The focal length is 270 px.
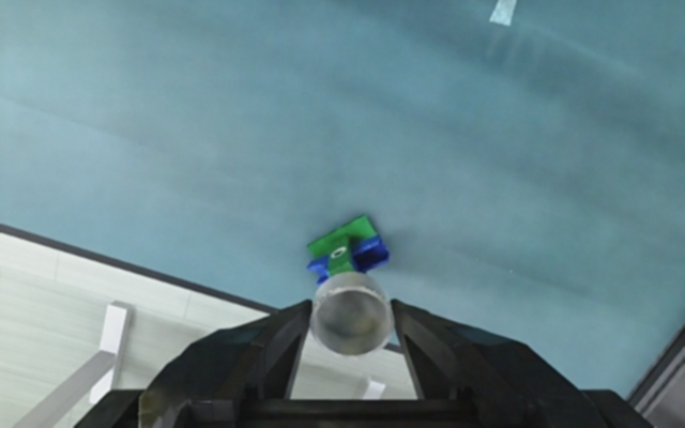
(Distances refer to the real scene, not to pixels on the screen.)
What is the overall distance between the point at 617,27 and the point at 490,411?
30.1 cm

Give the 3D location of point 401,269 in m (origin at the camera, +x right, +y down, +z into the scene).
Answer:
(0.057, 0.053, 0.255)

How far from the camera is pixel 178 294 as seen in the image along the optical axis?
1060 millimetres

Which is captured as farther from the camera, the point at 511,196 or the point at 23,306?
the point at 23,306

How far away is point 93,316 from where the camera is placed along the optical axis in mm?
1073

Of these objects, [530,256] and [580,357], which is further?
[580,357]

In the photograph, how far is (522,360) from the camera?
79 mm

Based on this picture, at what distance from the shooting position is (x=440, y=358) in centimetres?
9.2

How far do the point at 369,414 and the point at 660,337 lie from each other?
39.6 cm

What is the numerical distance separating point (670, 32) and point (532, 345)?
29.7cm

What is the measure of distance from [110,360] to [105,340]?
7.9 centimetres

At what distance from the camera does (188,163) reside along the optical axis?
225 mm

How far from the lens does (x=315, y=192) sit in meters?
0.234

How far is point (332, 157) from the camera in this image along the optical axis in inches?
8.94

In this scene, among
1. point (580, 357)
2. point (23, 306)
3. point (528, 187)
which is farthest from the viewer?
point (23, 306)

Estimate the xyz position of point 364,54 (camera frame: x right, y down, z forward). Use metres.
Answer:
(0.017, -0.126, 0.208)

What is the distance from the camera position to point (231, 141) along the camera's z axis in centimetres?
22.2
